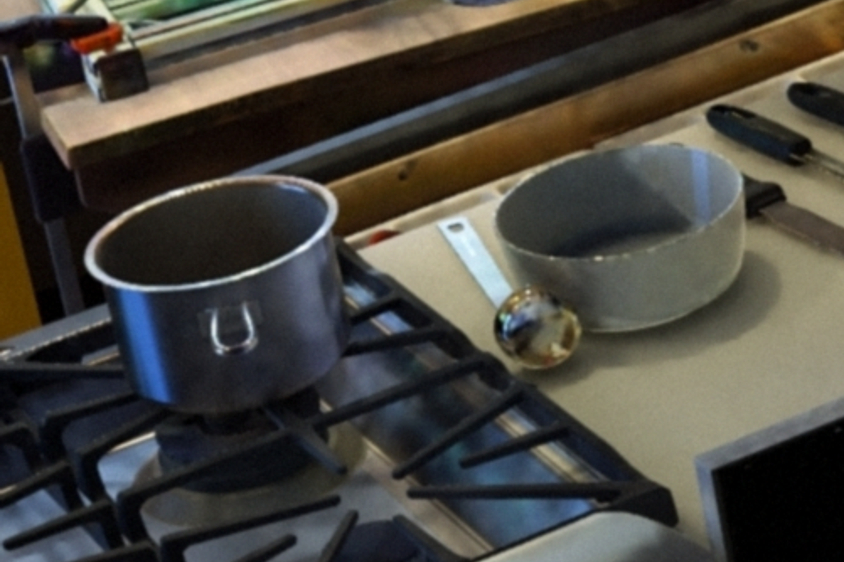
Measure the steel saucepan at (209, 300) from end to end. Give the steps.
True size ~ 15.5 cm
Endpoints: (114, 332), (336, 258)
Size in pixels = sqrt((336 - 114)**2 + (332 - 258)**2) = 234 px
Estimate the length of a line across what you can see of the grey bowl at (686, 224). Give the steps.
True size ~ 16.7 cm
Endpoints: (505, 262), (744, 214)
Size in pixels = sqrt((744 - 505)**2 + (262 - 214)**2) = 244 px
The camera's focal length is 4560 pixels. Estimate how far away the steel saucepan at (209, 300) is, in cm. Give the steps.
Depth = focal length * true size / size in pixels = 4560 * 15.5 / 234 = 302.1 cm
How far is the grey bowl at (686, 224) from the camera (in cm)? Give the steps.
Depth = focal length * true size / size in pixels = 4560 * 16.7 / 244 = 312.1 cm
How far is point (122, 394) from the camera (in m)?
3.064
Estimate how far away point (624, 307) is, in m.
3.093
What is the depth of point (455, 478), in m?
3.009
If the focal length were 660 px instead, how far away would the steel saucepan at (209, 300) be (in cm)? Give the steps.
Depth = focal length * true size / size in pixels = 660 * 15.5 / 234 = 43.7 cm
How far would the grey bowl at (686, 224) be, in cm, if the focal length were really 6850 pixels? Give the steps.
Depth = focal length * true size / size in pixels = 6850 * 16.7 / 244 = 468.8 cm
